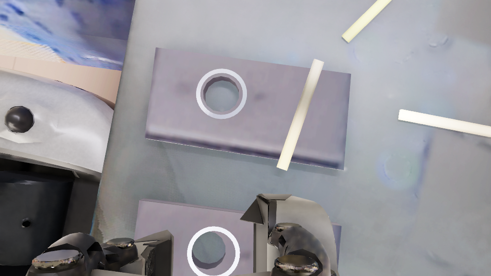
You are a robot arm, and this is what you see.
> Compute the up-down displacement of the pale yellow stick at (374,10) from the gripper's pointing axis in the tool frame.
up: 0.126 m
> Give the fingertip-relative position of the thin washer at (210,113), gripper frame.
left: 0.003 m, up: 0.067 m, forward: 0.015 m
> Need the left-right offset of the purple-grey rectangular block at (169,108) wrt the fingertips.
left: 0.025 m
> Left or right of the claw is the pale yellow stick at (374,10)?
right
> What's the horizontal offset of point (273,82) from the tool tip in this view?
right: 0.029 m
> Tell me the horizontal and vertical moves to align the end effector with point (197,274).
left: 0.009 m, down: 0.013 m
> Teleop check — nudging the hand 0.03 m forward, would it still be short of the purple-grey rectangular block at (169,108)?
no
